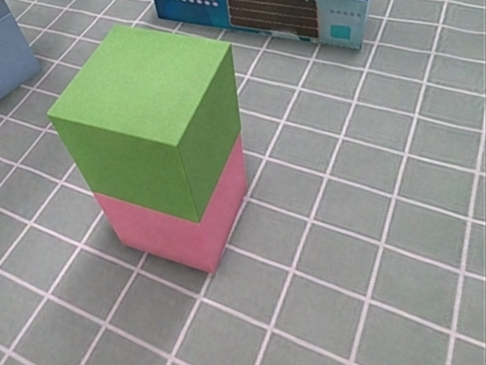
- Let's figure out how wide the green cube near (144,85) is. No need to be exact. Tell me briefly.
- 10 cm, roughly.
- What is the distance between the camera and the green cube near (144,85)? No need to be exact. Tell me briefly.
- 23 cm from the camera.
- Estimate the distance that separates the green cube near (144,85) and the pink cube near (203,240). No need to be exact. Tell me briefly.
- About 10 cm, straight-line.
